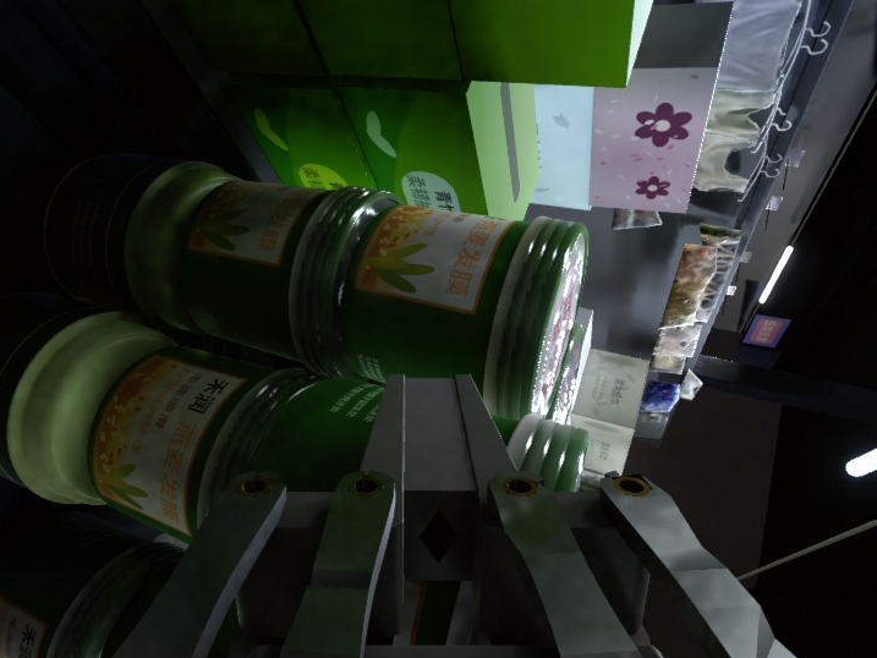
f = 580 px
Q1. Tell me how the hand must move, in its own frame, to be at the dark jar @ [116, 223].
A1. 6.0 in to the left, 1.3 in up, 5.8 in forward

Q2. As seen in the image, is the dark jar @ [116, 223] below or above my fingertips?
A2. above

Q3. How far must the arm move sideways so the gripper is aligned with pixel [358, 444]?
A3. 0.8 in to the left

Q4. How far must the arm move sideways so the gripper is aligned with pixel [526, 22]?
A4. 1.9 in to the right

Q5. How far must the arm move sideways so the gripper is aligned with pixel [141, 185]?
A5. 5.5 in to the left

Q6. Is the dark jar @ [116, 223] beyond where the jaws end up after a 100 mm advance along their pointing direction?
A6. yes

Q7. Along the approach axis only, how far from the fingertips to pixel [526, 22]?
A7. 5.9 in

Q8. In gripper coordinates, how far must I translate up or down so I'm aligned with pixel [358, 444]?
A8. 0.5 in down

